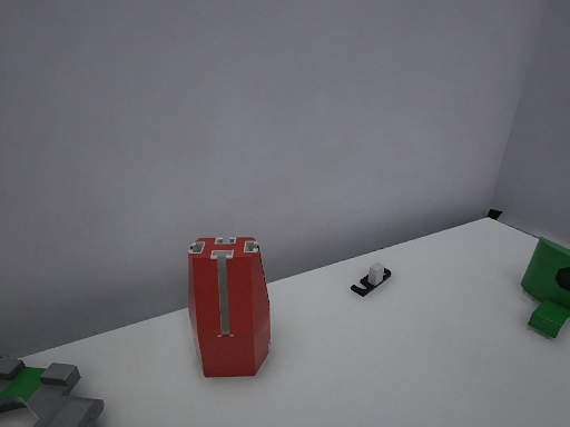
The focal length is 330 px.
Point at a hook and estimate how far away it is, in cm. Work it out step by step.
Location: (371, 285)
Opposite edges: (358, 293), (383, 268)
Size in pixels = sqrt((383 - 358)^2 + (293 - 268)^2) = 35 px
Real size: about 3.6 cm
Distance from the camera = focal length * real size / size in pixels = 330 * 3.6 / 35 = 33.9 cm
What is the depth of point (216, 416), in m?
0.212
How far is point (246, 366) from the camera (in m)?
0.231
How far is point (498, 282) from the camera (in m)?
0.336
